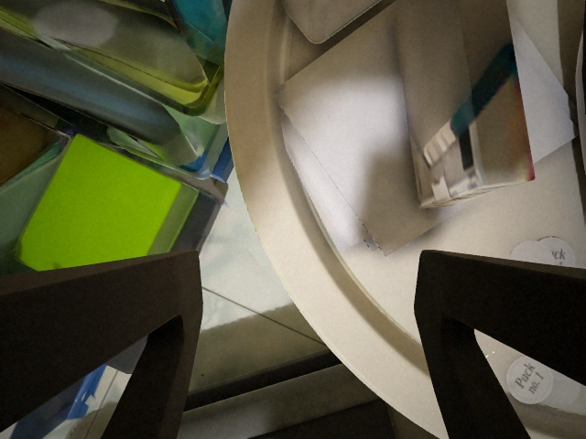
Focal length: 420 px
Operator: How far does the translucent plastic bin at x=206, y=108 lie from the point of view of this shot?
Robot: 256 mm
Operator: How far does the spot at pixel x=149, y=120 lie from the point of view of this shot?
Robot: 271 mm
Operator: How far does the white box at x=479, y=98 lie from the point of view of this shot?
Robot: 155 mm
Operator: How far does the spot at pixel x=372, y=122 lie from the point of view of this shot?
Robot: 239 mm
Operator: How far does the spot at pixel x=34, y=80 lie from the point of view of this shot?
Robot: 280 mm
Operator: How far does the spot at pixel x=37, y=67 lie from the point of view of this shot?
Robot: 272 mm
